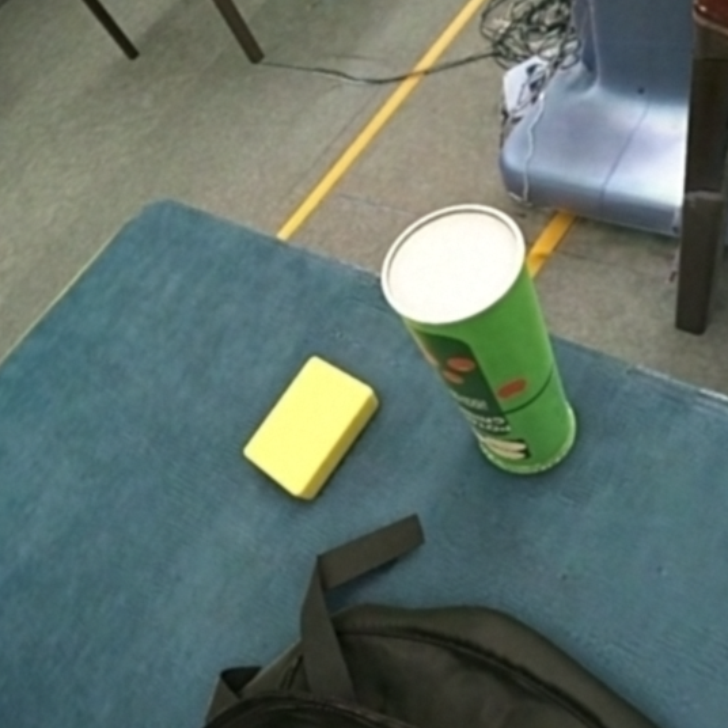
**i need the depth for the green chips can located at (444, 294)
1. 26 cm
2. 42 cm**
1.

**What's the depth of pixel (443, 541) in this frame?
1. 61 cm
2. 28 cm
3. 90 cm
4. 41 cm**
4.

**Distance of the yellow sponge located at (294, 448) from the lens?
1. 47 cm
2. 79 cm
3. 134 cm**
1.

